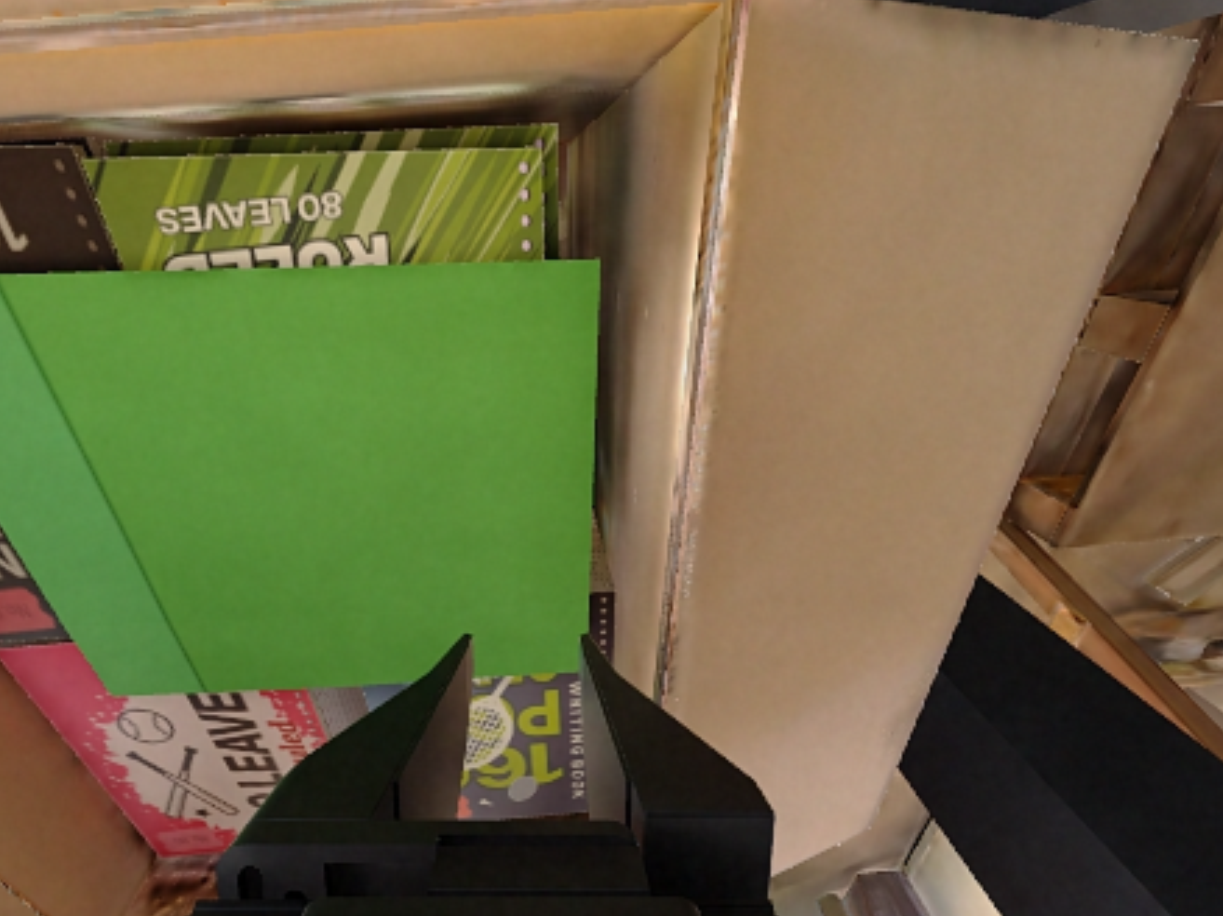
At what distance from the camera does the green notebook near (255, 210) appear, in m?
Around 0.18 metres.

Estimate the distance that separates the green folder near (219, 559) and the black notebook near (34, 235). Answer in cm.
Around 13 centimetres.

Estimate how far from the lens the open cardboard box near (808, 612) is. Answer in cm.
Around 22 centimetres.

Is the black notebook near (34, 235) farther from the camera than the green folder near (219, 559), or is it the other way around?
The green folder.

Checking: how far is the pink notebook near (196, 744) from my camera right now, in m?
Around 0.31 metres.

